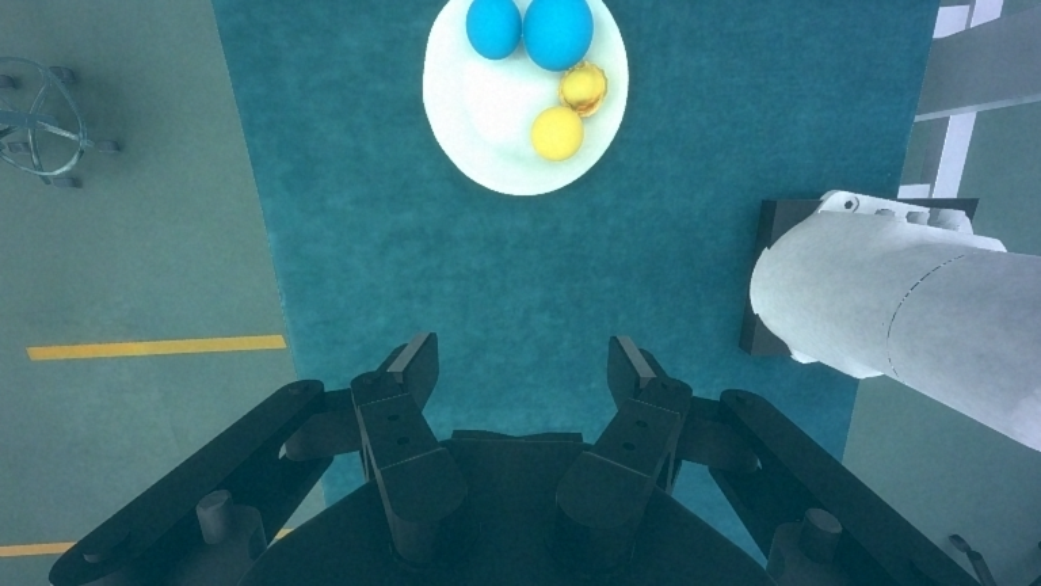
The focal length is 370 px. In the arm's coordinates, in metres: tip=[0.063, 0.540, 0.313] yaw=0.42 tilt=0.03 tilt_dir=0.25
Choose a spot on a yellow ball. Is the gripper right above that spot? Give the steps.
Yellow ball: at (553, 133)
Spot straight below the gripper: (521, 250)
Gap right in the image: about 0.028 m
Gap up in the image: about 0.114 m
Image right, in the arm's axes = (cos(yaw), sin(yaw)) = (cos(0.42), sin(0.42)) = (0.913, 0.408)
Image up, in the arm's axes = (-sin(yaw), cos(yaw)) = (-0.408, 0.913)
Move = gap right * image right + gap up * image up = 0.028 * (0.913, 0.408) + 0.114 * (-0.408, 0.913) = (-0.021, 0.116) m
Target = tip + move = (0.063, 0.540) + (-0.021, 0.116) = (0.042, 0.656) m
Distance to move = sqrt((-0.021)^2 + 0.116^2) = 0.118 m
Lined up (within 0.02 m)? 0.118 >= 0.02, so no
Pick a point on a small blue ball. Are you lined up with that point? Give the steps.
Small blue ball: at (496, 35)
Spot straight below the gripper: (521, 250)
Gap right in the image: about -0.023 m
Gap up in the image: about 0.191 m
Image right, in the arm's axes = (cos(yaw), sin(yaw)) = (cos(0.42), sin(0.42)) = (0.913, 0.408)
Image up, in the arm's axes = (-sin(yaw), cos(yaw)) = (-0.408, 0.913)
Move = gap right * image right + gap up * image up = -0.023 * (0.913, 0.408) + 0.191 * (-0.408, 0.913) = (-0.099, 0.165) m
Target = tip + move = (0.063, 0.540) + (-0.099, 0.165) = (-0.036, 0.705) m
Distance to move = sqrt((-0.099)^2 + 0.165^2) = 0.192 m
Lined up (within 0.02 m)? 0.192 >= 0.02, so no
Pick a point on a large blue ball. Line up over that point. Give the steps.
Large blue ball: at (550, 44)
Spot straight below the gripper: (521, 250)
Gap right in the image: about 0.022 m
Gap up in the image: about 0.183 m
Image right, in the arm's axes = (cos(yaw), sin(yaw)) = (cos(0.42), sin(0.42)) = (0.913, 0.408)
Image up, in the arm's axes = (-sin(yaw), cos(yaw)) = (-0.408, 0.913)
Move = gap right * image right + gap up * image up = 0.022 * (0.913, 0.408) + 0.183 * (-0.408, 0.913) = (-0.055, 0.176) m
Target = tip + move = (0.063, 0.540) + (-0.055, 0.176) = (0.008, 0.716) m
Distance to move = sqrt((-0.055)^2 + 0.176^2) = 0.184 m
Lined up before the move (within 0.02 m)? 0.184 >= 0.02, so no
